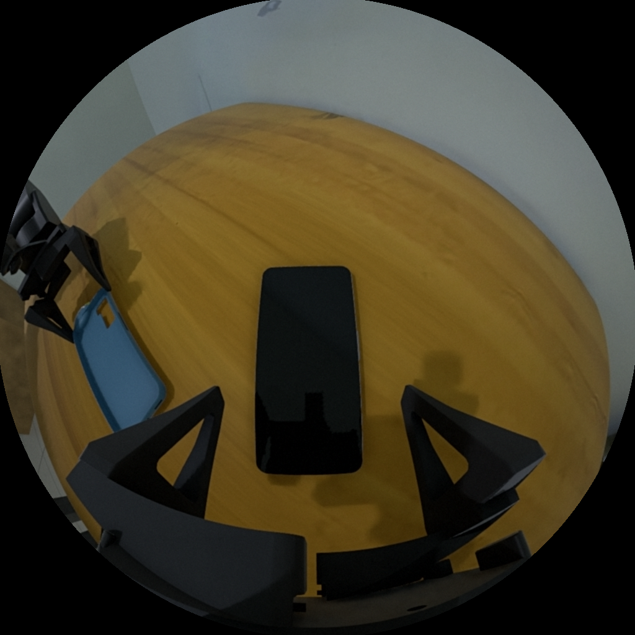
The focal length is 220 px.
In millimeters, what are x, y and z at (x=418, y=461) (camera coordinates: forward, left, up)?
(83, -48, -69)

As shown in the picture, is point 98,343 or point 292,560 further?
point 98,343

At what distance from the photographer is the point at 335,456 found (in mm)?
128

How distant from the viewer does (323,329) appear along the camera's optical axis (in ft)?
0.527

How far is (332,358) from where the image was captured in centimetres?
15.3

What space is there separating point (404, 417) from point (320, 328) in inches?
3.36

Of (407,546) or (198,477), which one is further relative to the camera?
(198,477)

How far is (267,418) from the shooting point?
137 mm

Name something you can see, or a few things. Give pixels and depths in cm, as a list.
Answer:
- blue phone case [105,359]: 15.0 cm

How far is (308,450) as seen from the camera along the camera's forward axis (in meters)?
0.130

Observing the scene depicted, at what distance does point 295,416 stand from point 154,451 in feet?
0.328

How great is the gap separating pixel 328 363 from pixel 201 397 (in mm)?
89

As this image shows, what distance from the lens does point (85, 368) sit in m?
0.138

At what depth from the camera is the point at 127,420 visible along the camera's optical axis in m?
0.133

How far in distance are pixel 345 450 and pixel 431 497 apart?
0.072 m

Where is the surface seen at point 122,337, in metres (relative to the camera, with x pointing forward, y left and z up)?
(0.160, 0.195, -0.020)

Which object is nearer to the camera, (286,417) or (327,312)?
(286,417)

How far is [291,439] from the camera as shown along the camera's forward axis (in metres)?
0.132
